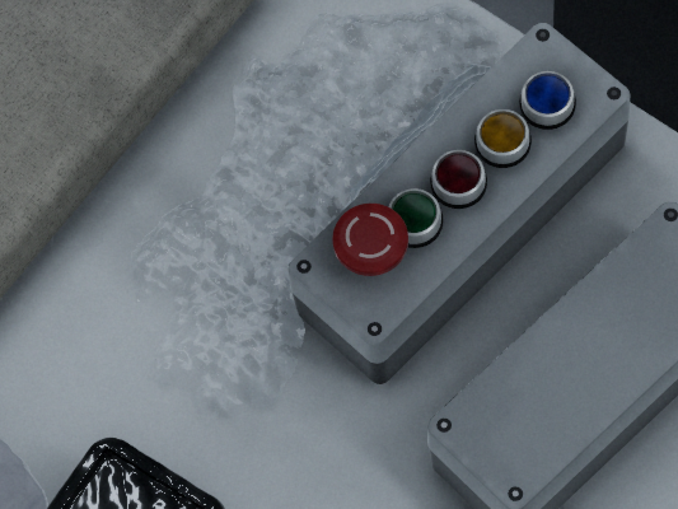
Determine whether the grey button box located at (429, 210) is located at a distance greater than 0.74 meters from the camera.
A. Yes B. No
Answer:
A
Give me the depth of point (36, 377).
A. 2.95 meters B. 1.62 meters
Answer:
B
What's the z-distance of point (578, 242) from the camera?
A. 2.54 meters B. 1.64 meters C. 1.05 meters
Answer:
B
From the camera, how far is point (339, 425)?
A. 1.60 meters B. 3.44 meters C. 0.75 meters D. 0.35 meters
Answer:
A
